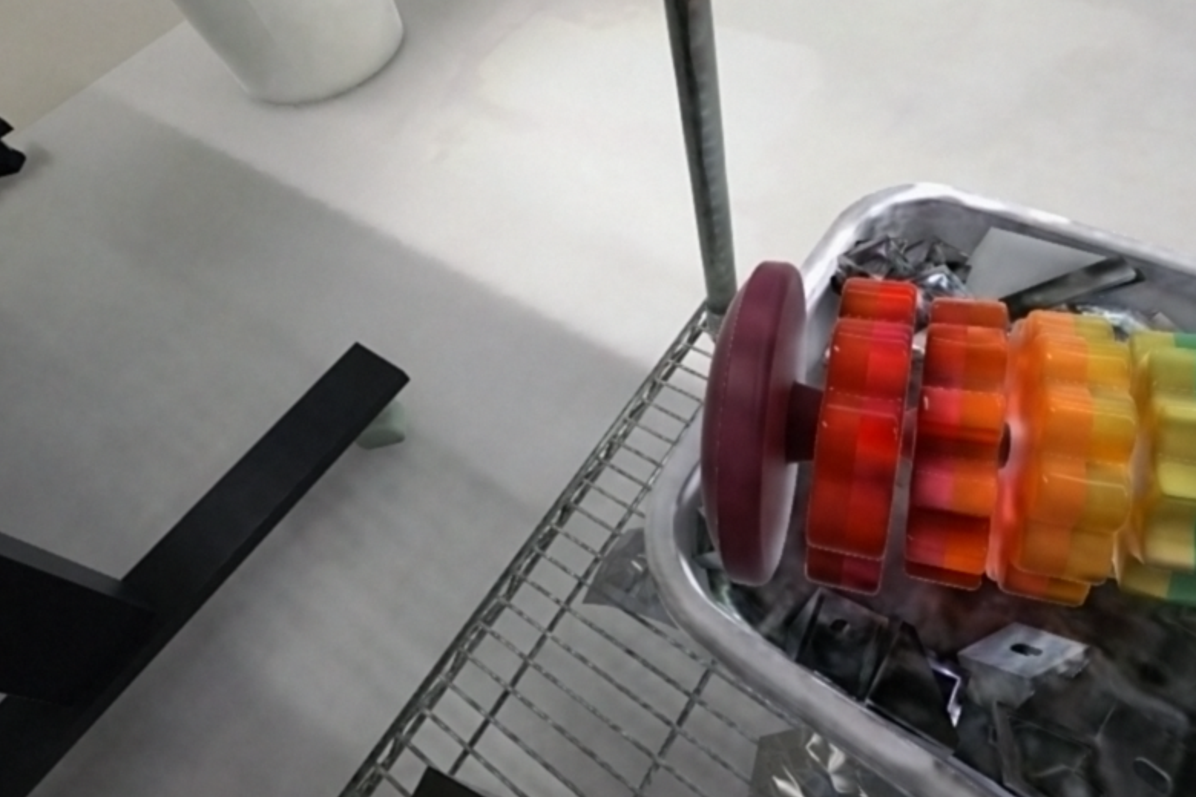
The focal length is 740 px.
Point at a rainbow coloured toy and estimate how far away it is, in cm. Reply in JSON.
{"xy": [735, 475], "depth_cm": 28.8}
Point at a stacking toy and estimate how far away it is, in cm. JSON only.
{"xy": [847, 448], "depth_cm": 27.7}
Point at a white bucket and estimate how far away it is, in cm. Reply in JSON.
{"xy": [304, 16], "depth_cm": 101.4}
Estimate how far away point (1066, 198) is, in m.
0.80
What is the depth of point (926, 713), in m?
0.31
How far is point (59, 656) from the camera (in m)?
0.54
